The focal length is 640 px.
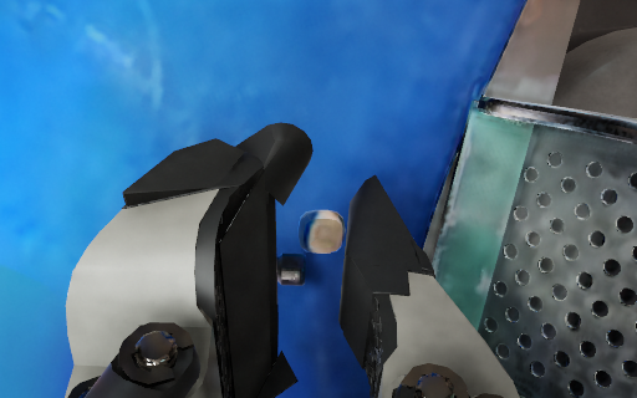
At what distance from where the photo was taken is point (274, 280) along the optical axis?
0.382 feet

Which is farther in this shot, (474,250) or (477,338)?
(474,250)

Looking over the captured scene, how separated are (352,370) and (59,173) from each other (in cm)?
9.3

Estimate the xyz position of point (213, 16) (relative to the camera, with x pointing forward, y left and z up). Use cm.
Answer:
(15.6, 2.6, 4.4)

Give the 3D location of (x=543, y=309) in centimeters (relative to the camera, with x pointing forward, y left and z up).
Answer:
(15.7, -5.5, -2.7)

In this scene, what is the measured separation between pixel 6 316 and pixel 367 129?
107 mm

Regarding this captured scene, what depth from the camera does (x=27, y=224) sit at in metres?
0.165

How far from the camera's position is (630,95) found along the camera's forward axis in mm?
658

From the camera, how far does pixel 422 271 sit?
0.109 meters

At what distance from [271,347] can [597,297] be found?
3.01 inches

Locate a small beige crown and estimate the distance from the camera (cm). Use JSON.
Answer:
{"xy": [324, 228], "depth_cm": 13.1}

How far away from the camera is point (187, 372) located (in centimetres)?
7.7

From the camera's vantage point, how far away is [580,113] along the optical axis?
0.141 meters

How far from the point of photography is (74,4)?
0.508 feet

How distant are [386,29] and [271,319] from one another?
0.257 feet

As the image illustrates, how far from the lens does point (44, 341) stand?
0.562 feet

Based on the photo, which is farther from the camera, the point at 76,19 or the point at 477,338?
the point at 76,19
